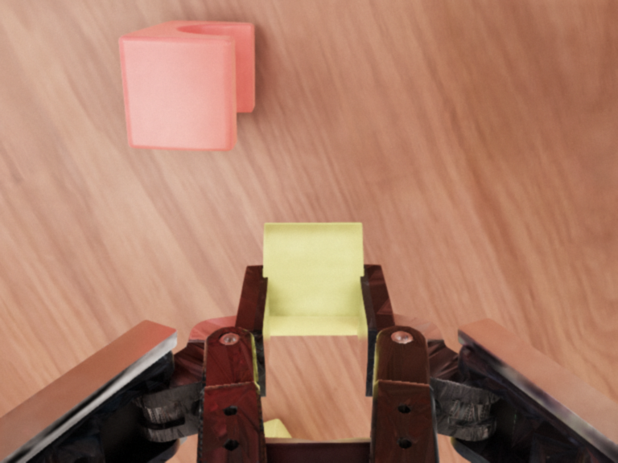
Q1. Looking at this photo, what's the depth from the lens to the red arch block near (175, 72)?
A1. Roughly 15.5 centimetres.

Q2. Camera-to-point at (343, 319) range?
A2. Roughly 17.5 centimetres.

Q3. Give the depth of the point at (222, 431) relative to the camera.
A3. Roughly 10.7 centimetres.

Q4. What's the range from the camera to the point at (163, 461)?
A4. Roughly 13.9 centimetres.

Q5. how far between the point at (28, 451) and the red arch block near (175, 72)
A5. Roughly 9.5 centimetres.

